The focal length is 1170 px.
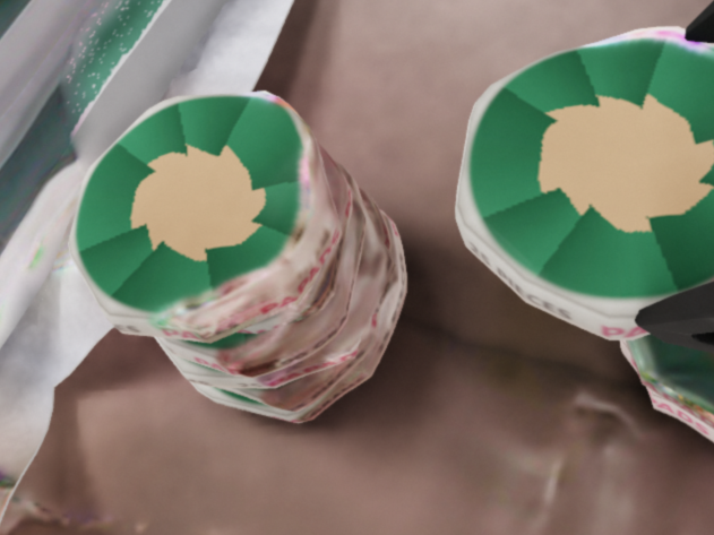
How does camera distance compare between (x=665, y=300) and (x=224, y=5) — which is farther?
(x=224, y=5)

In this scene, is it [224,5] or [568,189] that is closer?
[568,189]

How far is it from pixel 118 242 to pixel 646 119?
0.577 ft

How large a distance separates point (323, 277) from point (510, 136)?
0.091 metres

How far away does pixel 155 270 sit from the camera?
0.380 meters

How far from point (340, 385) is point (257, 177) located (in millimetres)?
96

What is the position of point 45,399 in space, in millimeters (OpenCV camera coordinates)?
(-128, 55, 481)

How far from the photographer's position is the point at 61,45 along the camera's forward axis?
1.704 feet

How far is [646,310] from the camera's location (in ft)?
0.964

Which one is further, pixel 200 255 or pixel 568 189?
pixel 200 255

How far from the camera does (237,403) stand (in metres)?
0.450

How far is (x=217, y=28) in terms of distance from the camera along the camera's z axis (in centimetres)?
52.9

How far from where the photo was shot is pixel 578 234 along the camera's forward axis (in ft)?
1.018

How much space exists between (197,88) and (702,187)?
0.867 ft

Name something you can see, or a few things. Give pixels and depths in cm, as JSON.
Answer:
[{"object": "round green packet", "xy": [641, 216], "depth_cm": 31.1}]

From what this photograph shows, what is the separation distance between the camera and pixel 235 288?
37.1 centimetres

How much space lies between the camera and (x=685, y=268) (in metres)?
0.302

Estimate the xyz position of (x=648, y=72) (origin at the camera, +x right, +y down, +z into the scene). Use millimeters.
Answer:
(83, -55, 330)
